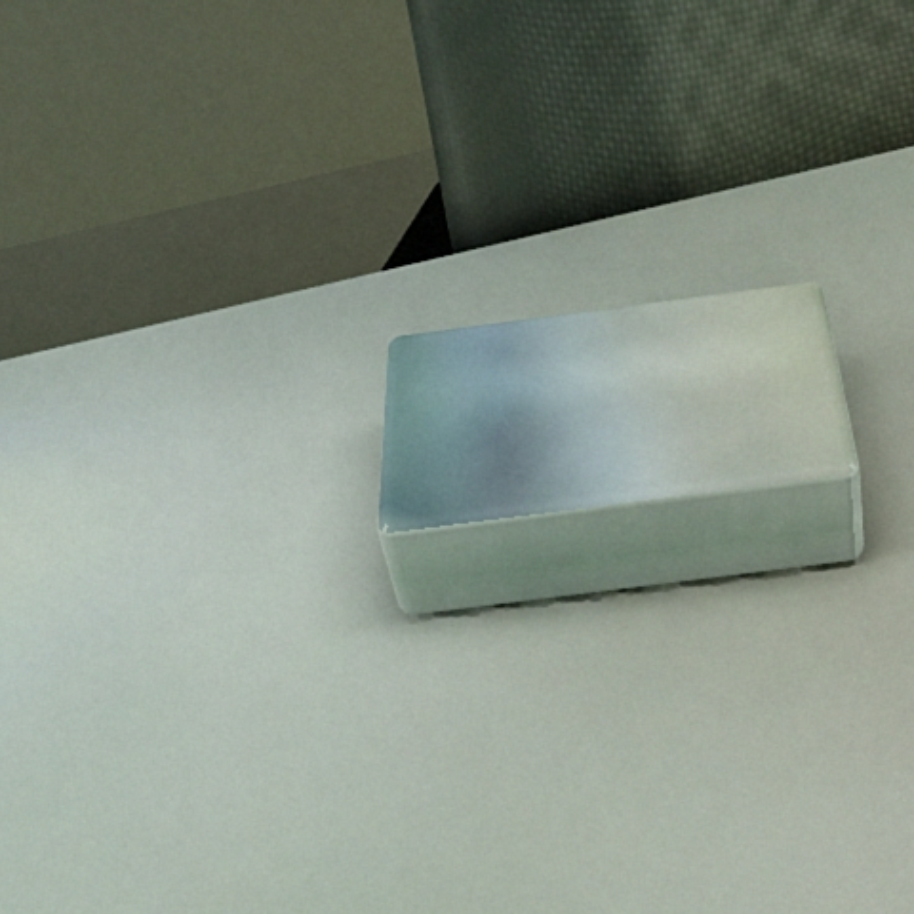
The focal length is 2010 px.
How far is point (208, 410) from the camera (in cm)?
60.6
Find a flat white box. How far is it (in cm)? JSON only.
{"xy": [577, 497], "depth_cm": 50.7}
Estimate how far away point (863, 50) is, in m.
0.669
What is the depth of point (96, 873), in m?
0.483
